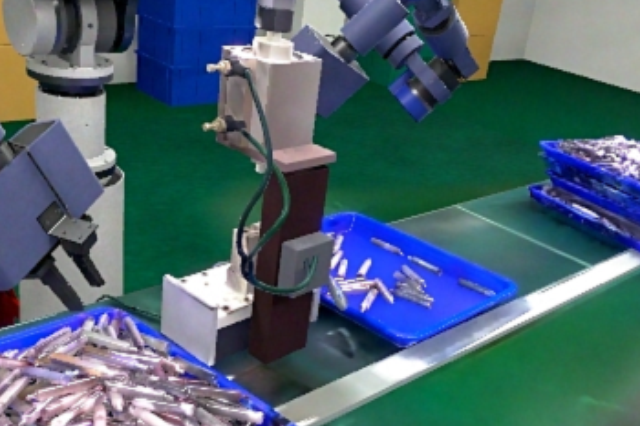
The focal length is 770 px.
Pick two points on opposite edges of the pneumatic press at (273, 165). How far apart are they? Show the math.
Physical size ≈ 36.6 cm
Opposite edges: (254, 40), (301, 348)
Size in the image = sqrt((301 - 254)^2 + (348 - 40)^2) = 312 px
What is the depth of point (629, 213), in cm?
143.0
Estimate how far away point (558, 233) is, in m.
1.441
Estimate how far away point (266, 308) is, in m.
0.879
